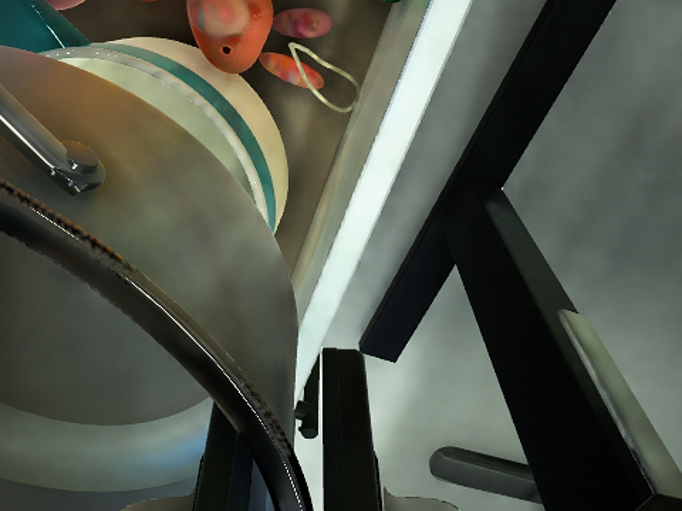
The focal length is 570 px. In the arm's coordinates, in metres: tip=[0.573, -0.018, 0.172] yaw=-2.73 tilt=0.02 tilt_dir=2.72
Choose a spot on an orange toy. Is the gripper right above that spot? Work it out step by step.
Orange toy: at (246, 30)
Where the gripper would land: (315, 96)
Offset right in the picture: about -0.025 m
Offset up in the picture: about 0.034 m
Picture right, in the arm's axes = (cos(yaw), sin(yaw)) = (cos(-2.73), sin(-2.73)) = (-0.916, -0.400)
Picture up, in the arm's axes = (-sin(yaw), cos(yaw)) = (0.400, -0.916)
Move = offset right * picture right + offset up * picture up = -0.025 * (-0.916, -0.400) + 0.034 * (0.400, -0.916) = (0.037, -0.021) m
Goal = tip + move = (0.573, -0.018) + (0.037, -0.021) = (0.610, -0.039) m
Length of the move = sqrt(0.037^2 + (-0.021)^2) = 0.043 m
Lined up (within 0.02 m)? 0.043 >= 0.02, so no
